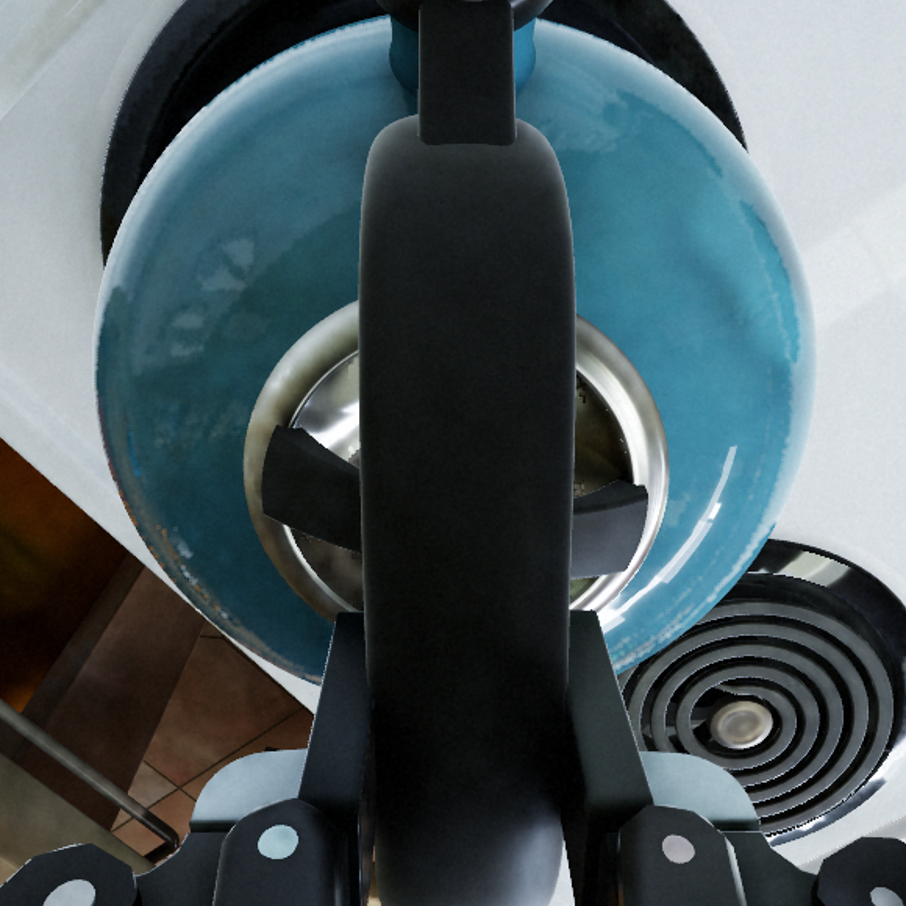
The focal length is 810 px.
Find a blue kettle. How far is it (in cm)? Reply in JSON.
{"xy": [466, 99], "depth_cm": 12.5}
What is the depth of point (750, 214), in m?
0.185
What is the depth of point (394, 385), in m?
0.103
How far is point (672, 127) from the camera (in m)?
0.179
